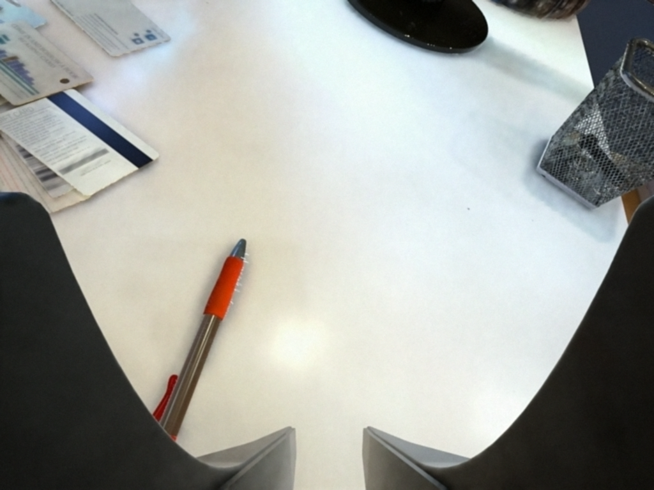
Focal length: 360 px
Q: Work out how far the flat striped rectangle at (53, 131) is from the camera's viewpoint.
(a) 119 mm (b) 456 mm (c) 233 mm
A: (c) 233 mm
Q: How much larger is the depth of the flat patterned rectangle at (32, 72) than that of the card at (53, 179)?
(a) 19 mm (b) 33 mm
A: (b) 33 mm
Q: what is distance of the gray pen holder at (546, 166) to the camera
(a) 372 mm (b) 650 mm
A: (a) 372 mm
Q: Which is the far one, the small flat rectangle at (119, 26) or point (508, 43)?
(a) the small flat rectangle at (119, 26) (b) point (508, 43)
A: (b) point (508, 43)
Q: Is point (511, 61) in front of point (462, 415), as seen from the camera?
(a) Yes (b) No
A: (b) No
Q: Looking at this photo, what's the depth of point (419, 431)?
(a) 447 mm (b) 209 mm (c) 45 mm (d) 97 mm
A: (b) 209 mm
